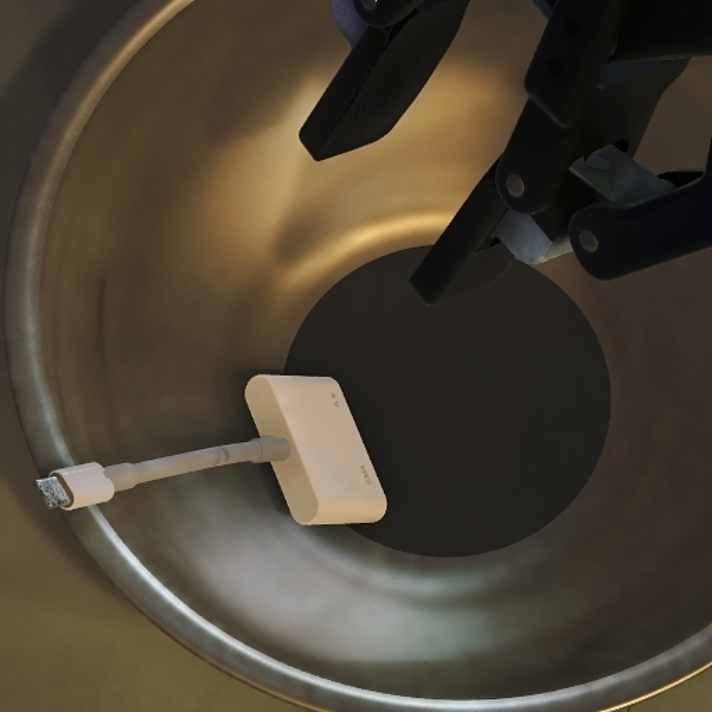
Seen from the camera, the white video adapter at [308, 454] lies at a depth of 62 cm.
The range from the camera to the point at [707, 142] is 64 cm.
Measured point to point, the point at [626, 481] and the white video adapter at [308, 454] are 8 cm apart.
